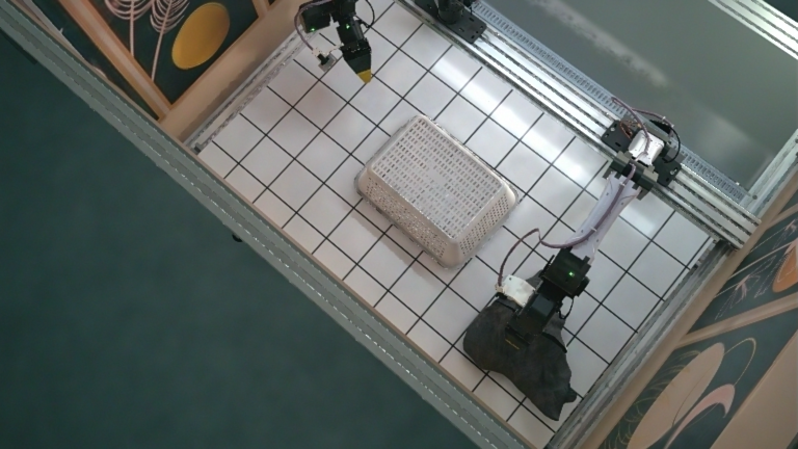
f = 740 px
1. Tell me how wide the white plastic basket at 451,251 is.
That'd be about 0.3m.
